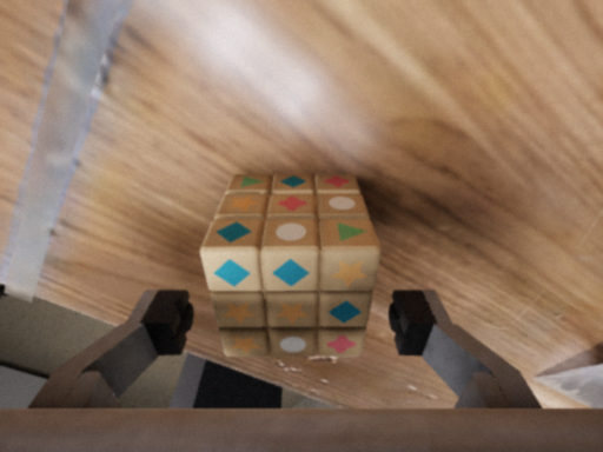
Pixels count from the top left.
Input: Nearer to camera: the wooden cube toy seen at (278, 292), or the spot at (199, 337)?
Output: The wooden cube toy seen at (278, 292).
Input: Give the depth of the spot at (270, 265) relative to the camera.
Output: Approx. 95 millimetres.
Input: Looking at this photo, would you say the spot at (22, 290) is nearer to the camera than the spot at (147, 168)? Write 1 for yes and 0 for no.
Output: 0
Input: what depth is the spot at (116, 343) at
Output: Approx. 92 millimetres.
Input: Camera-to-spot at (70, 447) range?
Output: Approx. 62 millimetres.
Input: Checking: how far is the spot at (38, 153) from my camera right now?
Output: Approx. 133 millimetres.
Input: Checking: how far is the spot at (22, 290) from the wooden cube toy seen at (278, 292)?
Output: Approx. 176 millimetres.
